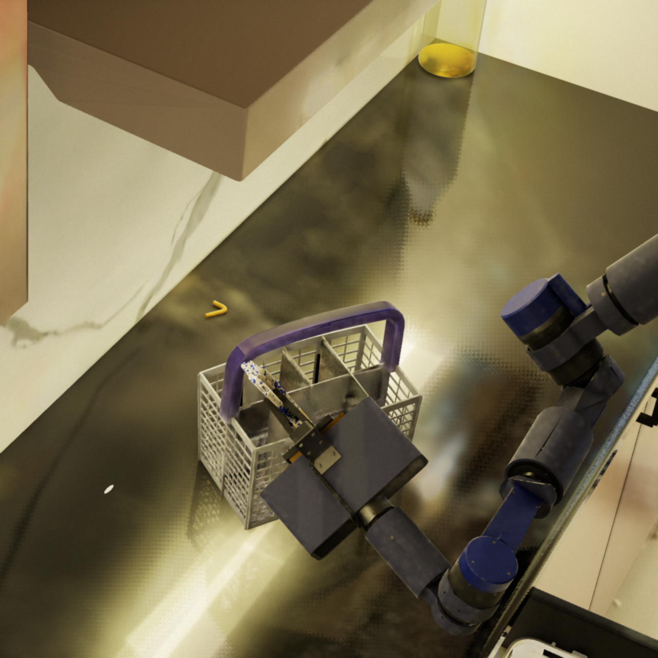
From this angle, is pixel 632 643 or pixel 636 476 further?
pixel 636 476

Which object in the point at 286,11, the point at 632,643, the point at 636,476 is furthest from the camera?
the point at 636,476

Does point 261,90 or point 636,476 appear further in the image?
point 636,476

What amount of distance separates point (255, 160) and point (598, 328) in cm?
82.5

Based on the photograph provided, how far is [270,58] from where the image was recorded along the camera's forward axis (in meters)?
1.135

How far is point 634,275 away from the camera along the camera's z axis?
1.833 m

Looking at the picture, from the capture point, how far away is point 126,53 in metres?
1.114

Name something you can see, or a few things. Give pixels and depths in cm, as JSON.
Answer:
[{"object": "grey cutlery basket", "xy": [247, 435], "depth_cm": 189.9}]

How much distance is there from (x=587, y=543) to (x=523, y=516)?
706 mm

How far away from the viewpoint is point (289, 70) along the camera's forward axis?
112.8cm

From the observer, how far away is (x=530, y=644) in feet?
6.714

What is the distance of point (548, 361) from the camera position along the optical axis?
1.886m

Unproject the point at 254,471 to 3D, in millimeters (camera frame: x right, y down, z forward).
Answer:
(-78, 149, 1835)

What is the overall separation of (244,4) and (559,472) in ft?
2.479

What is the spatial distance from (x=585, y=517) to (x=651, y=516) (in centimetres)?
76.6

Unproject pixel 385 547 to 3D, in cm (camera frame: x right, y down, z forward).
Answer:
(5.5, 21.4, 172.1)

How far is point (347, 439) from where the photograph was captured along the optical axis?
5.762 feet

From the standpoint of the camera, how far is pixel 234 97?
3.583 ft
